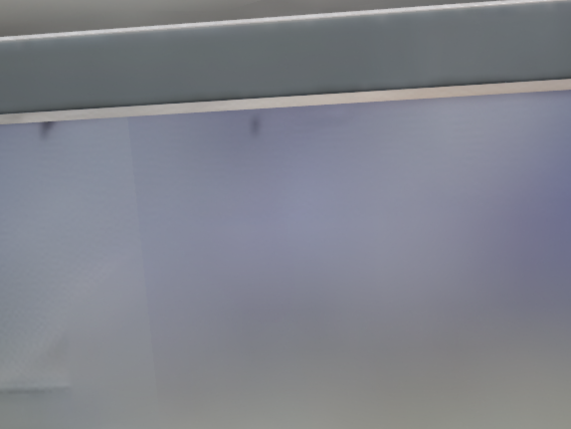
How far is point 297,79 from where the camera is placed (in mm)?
403

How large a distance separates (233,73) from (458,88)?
0.443 ft

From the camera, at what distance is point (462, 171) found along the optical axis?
0.53 metres

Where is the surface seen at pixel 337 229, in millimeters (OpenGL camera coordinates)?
(27, -8, -548)

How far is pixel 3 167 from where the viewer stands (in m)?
0.57

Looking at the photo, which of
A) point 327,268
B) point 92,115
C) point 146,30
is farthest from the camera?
point 327,268

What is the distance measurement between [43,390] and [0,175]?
0.12 meters

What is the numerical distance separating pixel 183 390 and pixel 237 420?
0.03 metres

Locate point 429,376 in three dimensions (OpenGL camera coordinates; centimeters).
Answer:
(7.7, -8.7, -55.8)

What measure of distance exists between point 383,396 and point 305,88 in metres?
0.22

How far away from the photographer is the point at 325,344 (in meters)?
0.56

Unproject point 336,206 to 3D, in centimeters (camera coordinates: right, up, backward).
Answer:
(2.7, 0.4, -54.6)

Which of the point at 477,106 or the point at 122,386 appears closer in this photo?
the point at 477,106

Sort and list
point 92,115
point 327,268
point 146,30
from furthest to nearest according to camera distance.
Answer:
1. point 327,268
2. point 92,115
3. point 146,30

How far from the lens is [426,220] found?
1.774 feet

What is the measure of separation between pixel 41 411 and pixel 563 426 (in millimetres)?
289

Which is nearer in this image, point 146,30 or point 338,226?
point 146,30

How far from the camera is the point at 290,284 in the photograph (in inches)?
21.97

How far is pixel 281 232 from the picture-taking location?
1.814 ft

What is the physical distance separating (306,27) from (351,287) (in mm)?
192

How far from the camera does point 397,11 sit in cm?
39.4

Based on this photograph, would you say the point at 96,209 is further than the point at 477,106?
Yes

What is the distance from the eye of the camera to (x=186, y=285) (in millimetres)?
566
